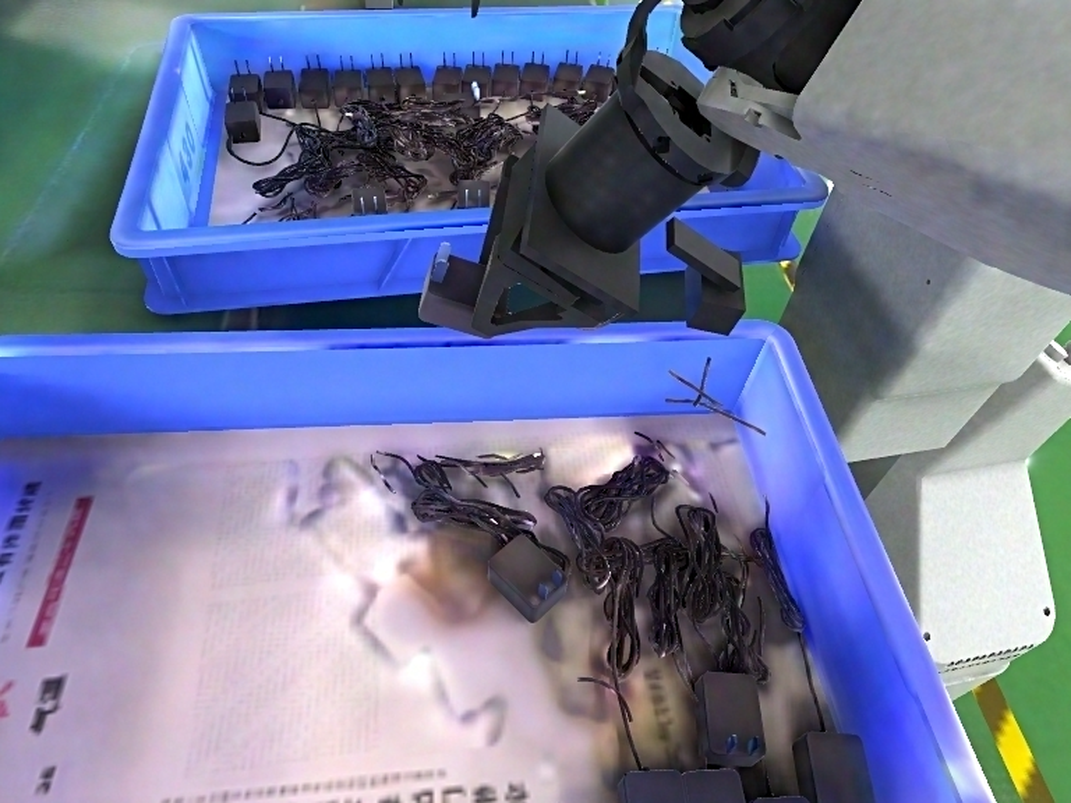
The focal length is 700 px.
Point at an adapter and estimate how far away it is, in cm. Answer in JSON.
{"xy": [460, 290], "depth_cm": 39.3}
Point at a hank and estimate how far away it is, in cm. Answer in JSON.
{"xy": [625, 628], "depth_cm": 46.5}
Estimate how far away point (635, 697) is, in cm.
44.0
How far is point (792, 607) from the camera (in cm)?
47.4
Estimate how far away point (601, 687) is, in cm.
44.3
